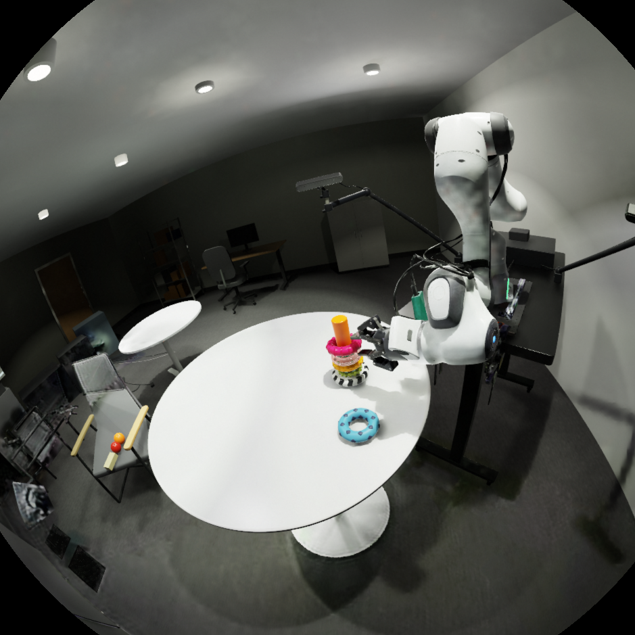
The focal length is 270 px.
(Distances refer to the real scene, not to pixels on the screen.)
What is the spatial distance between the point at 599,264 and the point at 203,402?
2.167 meters

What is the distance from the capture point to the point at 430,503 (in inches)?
46.76

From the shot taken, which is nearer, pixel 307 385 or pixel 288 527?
pixel 288 527

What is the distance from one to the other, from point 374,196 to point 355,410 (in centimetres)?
95.3

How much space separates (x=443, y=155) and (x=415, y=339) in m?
0.349

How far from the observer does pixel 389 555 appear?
38.70 inches

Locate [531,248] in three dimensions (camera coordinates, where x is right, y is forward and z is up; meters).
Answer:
(1.101, 1.056, 0.357)

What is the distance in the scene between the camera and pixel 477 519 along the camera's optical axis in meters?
0.993

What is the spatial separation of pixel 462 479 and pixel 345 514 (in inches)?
28.55

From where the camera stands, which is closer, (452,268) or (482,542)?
(452,268)

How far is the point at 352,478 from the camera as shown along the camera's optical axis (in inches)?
18.85

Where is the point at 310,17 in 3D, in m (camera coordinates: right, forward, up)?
(-0.067, 0.802, 1.607)

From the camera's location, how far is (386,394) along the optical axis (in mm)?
665

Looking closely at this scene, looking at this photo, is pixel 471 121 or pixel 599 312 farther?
pixel 599 312

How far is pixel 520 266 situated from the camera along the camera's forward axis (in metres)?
1.114

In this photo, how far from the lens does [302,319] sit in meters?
1.143

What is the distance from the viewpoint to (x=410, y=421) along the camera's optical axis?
569mm
